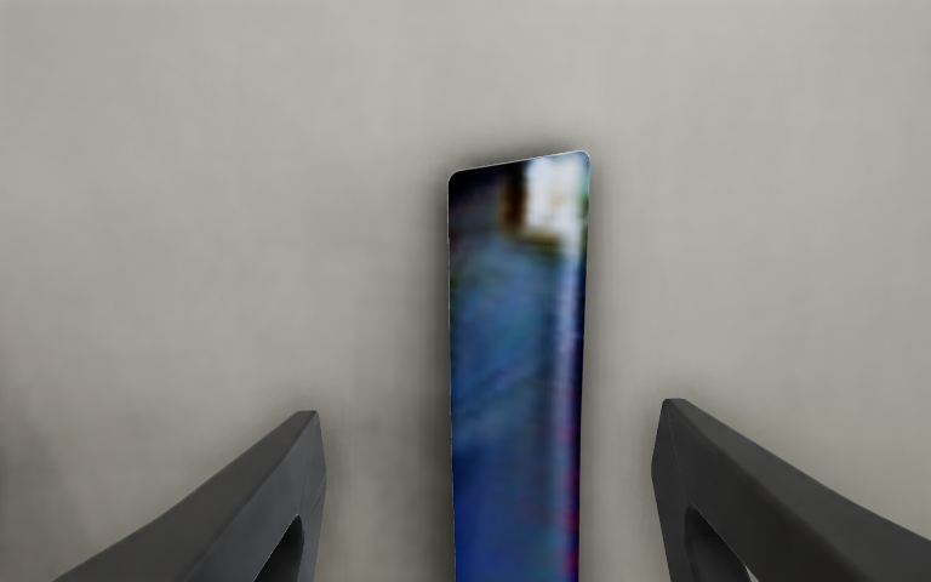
Prompt: In end-effector terms, how much left/right and up/down until the tool tip points at the spot at (548, 239)? [mm]
Response: Right 9 mm and up 26 mm.

Prompt: Which side of the fingers is the spot at (530, 332) on, and how far over? [mm]
Response: Right 6 mm.

Prompt: what correction lines the end effector up with the spot at (566, 250)? horizontal and vertical
[mm]
Response: Right 12 mm and up 24 mm.

Prompt: How much more forward travel do the fingers need to be level with the spot at (548, 239)? [mm]
Response: 14 mm.

Prompt: How far does the hand need to go straight ahead to be even with the spot at (530, 332)? [mm]
Response: 8 mm.

Prompt: how far ahead along the gripper direction is the spot at (566, 250)
[mm]
Response: 13 mm.

